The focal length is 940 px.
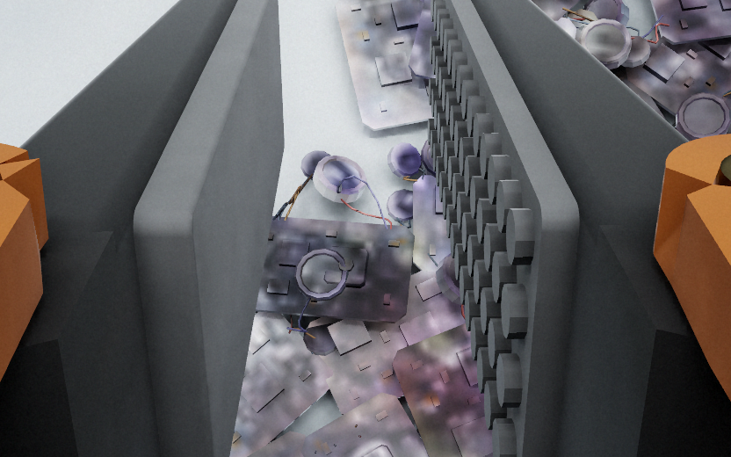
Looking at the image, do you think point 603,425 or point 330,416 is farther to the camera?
point 330,416

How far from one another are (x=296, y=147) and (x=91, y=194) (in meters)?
0.103

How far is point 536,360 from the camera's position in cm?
5.2

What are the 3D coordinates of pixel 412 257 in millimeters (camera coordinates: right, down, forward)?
(7, 5, 144)

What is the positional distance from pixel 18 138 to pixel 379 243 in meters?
0.061

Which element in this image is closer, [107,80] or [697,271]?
[697,271]

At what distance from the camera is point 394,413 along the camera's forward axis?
13.3 centimetres

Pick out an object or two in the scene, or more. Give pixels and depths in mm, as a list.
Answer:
- circuit board (371, 250): 140 mm

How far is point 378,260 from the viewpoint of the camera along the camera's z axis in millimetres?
139

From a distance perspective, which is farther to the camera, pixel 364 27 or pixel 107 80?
pixel 364 27

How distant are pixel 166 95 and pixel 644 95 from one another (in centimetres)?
10.5

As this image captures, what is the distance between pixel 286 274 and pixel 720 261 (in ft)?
0.358

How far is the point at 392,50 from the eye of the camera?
0.153m

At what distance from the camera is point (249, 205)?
0.075m

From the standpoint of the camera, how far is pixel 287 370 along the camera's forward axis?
0.135m

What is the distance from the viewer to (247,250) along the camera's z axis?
0.073 metres

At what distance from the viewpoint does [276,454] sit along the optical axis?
131mm

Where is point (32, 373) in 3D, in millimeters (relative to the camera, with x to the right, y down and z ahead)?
(-13, 6, 36)
